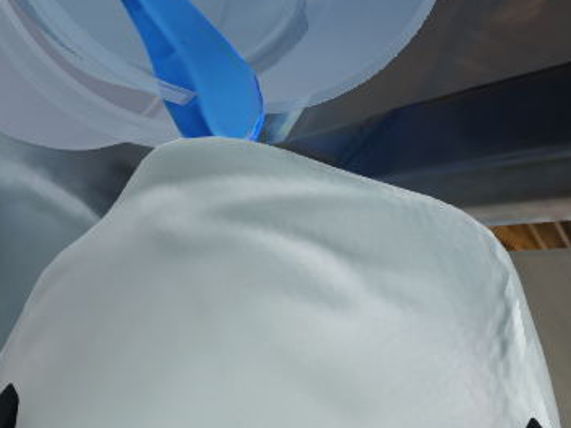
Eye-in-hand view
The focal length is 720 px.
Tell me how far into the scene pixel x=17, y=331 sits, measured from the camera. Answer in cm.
11.9 centimeters
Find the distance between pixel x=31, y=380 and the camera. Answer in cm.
10.7 centimeters
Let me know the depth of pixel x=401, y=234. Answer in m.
0.105 meters
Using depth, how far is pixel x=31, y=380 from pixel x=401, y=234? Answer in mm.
59 millimeters
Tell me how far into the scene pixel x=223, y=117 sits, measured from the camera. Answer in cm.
22.4 centimeters
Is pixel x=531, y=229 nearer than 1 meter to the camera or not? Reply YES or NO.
YES
